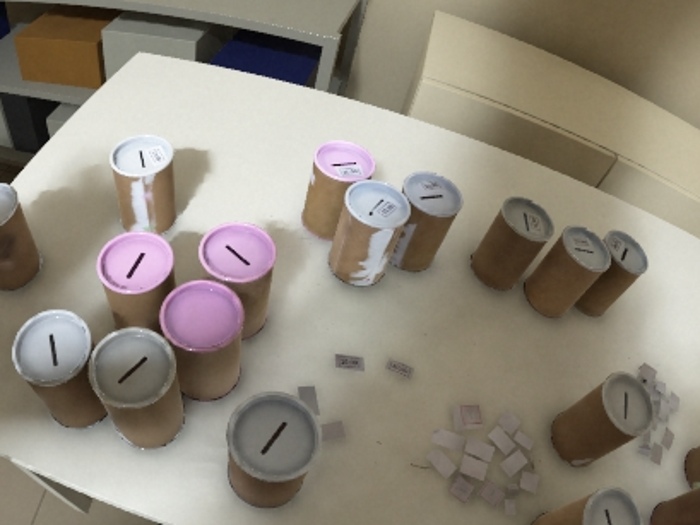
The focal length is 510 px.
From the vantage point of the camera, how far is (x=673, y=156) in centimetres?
111.9

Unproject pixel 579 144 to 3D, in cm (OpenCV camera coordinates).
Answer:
(49.8, -26.6, 102.0)

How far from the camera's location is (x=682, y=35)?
1.159 metres

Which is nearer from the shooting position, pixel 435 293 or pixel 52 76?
pixel 435 293

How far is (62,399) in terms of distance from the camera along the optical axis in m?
0.369

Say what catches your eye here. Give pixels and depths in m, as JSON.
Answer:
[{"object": "brown tube", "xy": [146, 421], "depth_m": 0.377}, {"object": "lidded tube", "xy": [505, 255], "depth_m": 0.601}]

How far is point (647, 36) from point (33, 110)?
1877 millimetres

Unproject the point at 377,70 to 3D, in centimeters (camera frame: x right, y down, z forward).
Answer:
(8.7, -60.0, 151.9)

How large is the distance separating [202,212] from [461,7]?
42.22 inches

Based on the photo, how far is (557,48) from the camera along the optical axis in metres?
1.320

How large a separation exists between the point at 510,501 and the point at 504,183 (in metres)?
0.506

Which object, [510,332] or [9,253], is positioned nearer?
[9,253]

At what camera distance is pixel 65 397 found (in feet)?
1.210

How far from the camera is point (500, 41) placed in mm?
1252

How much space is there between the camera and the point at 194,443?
444mm

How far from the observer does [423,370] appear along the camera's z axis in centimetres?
55.0

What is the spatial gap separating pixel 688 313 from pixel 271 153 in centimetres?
72.0

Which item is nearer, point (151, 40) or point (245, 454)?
point (245, 454)
